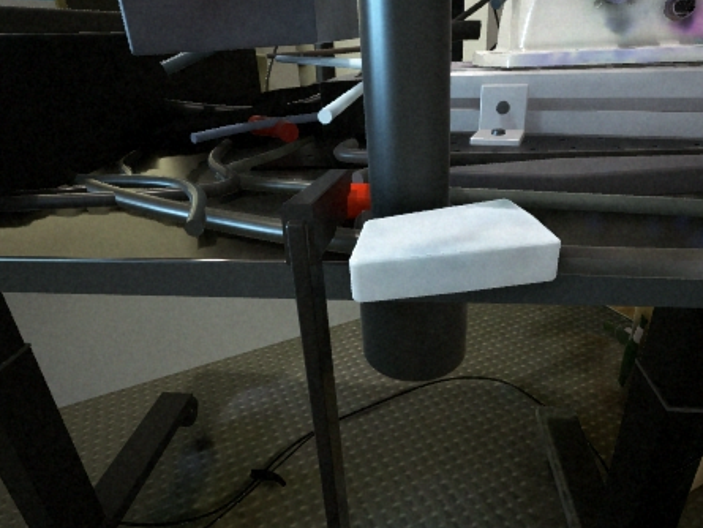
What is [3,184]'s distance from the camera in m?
0.260

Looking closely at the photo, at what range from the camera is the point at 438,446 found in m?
1.030

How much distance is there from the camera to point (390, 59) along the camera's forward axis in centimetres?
15.4

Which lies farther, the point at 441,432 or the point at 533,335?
the point at 533,335

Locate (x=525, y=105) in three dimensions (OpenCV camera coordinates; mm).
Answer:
(126, -115, 329)

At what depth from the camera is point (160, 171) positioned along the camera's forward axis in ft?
1.057

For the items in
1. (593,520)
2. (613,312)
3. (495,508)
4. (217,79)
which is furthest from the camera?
(613,312)

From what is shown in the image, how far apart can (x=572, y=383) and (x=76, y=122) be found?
120.6cm

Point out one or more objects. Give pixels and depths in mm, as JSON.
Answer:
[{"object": "grey box", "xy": [296, 19], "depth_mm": 232}, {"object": "white adapter", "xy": [400, 256], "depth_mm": 140}]

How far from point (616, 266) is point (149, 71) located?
38.9 cm

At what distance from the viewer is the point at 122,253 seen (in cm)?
19.9

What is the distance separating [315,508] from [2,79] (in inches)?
35.02

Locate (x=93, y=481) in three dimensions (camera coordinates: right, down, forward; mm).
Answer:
(-549, 463, 1021)

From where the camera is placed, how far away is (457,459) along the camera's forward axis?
0.996m

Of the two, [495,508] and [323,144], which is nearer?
[323,144]

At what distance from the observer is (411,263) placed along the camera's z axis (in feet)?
0.463

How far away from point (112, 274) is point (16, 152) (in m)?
0.132

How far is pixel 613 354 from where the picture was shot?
1256 mm
